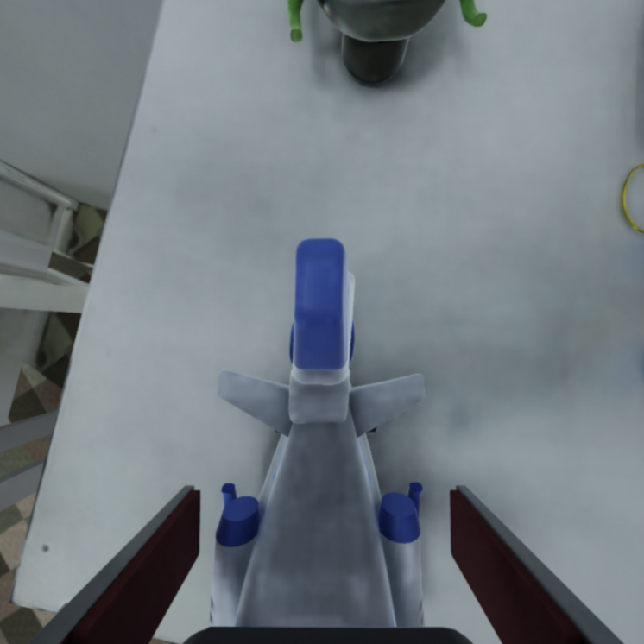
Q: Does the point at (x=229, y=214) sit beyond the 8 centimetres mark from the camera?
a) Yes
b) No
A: a
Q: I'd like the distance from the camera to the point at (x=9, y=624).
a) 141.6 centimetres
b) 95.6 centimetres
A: b
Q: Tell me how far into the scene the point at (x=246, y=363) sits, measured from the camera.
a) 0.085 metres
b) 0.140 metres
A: b
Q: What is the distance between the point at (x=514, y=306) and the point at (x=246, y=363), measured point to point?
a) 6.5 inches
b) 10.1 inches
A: a
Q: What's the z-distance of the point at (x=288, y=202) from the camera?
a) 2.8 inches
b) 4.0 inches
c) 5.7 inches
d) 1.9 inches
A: c
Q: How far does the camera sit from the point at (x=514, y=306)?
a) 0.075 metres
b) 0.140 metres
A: b
